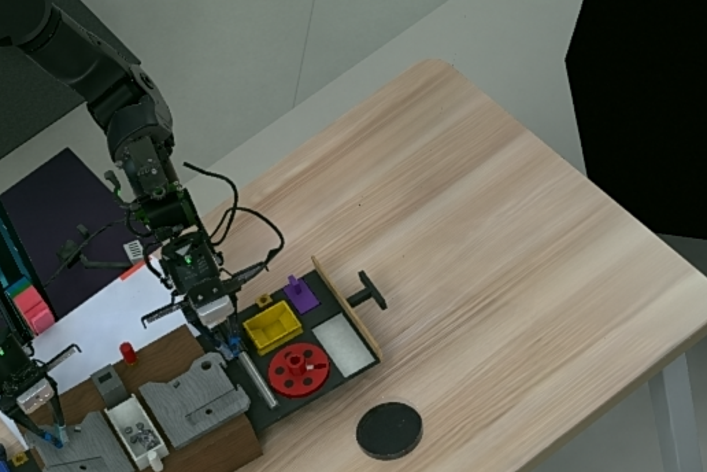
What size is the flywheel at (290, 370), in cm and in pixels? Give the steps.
Real span ≈ 7.8 cm
Edges: (268, 370), (329, 370)
Span in the image = 329 − 268 = 61 px
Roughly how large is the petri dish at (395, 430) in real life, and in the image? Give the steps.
Real span ≈ 8.7 cm
Edges: (354, 439), (421, 417)
Span in the image = √((421 − 354)² + (439 − 417)²) = 71 px
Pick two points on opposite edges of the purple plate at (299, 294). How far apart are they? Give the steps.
Real span ≈ 5.1 cm
Edges: (287, 277), (311, 310)
Span in the image = √((311 − 287)² + (310 − 277)²) = 41 px
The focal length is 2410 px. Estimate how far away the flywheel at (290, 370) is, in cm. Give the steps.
Distance from the camera = focal length × real span / span in the image = 2410 × 7.8 / 61 = 308.2 cm
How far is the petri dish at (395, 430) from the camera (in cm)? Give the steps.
Distance from the camera = focal length × real span / span in the image = 2410 × 8.7 / 71 = 295.3 cm
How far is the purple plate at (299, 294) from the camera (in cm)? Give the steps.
Distance from the camera = focal length × real span / span in the image = 2410 × 5.1 / 41 = 299.8 cm
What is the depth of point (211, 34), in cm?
447.7
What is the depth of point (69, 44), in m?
2.94
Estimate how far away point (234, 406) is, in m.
2.94
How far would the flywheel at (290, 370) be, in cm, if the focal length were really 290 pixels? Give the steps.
Distance from the camera = focal length × real span / span in the image = 290 × 7.8 / 61 = 37.1 cm
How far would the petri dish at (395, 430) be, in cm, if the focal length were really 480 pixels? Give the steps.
Distance from the camera = focal length × real span / span in the image = 480 × 8.7 / 71 = 58.8 cm
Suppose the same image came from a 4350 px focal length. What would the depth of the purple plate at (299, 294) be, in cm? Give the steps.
Distance from the camera = focal length × real span / span in the image = 4350 × 5.1 / 41 = 541.1 cm
